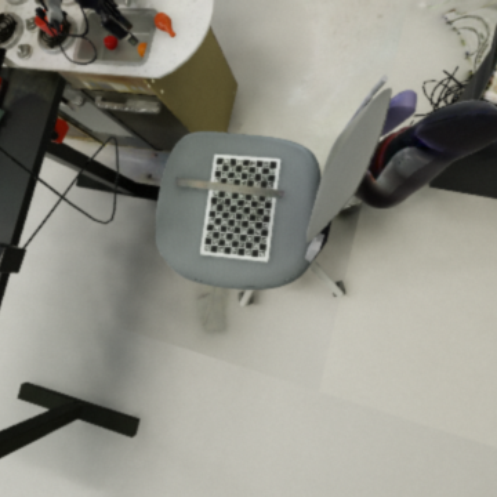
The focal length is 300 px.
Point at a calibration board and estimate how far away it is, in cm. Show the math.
Position in the image: (243, 227)
Endpoints: (204, 222), (271, 230)
Size in pixels = sqrt((271 - 204)^2 + (230 - 222)^2) = 67 px
Actual size ≈ 19.9 cm
Distance = focal length * actual size / size in pixels = 300 * 19.9 / 67 = 89.1 cm
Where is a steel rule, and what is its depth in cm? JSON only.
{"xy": [257, 191], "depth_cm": 85.9}
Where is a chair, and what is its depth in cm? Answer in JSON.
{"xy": [184, 235], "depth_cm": 88.8}
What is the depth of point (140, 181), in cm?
145.9
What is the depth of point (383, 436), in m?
1.140
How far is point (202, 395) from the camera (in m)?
1.270
